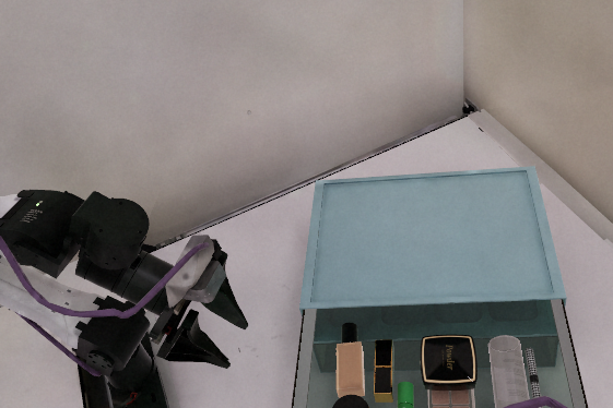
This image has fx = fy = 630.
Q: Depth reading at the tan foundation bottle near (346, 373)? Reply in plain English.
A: The depth is 776 mm.
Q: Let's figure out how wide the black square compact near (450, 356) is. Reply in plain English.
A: My estimate is 67 mm.
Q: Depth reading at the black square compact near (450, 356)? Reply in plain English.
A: It's about 759 mm away.
